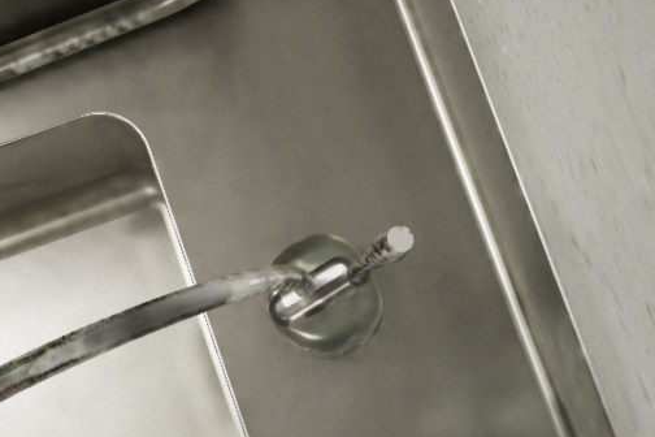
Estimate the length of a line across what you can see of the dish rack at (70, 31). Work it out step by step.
Actual size ≈ 1.4 cm
Edge pixels: (31, 35), (43, 64)
Size in pixels = √((43 − 31)² + (64 − 35)²) = 31 px
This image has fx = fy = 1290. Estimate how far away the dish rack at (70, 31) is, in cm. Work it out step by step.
Depth = focal length × actual size ÷ size in pixels = 1290 × 1.4 ÷ 31 = 58.3 cm
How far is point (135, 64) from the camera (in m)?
0.598
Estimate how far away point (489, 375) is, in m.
0.572
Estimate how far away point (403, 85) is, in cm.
59.0
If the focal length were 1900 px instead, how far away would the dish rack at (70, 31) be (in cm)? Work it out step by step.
Depth = focal length × actual size ÷ size in pixels = 1900 × 1.4 ÷ 31 = 85.8 cm
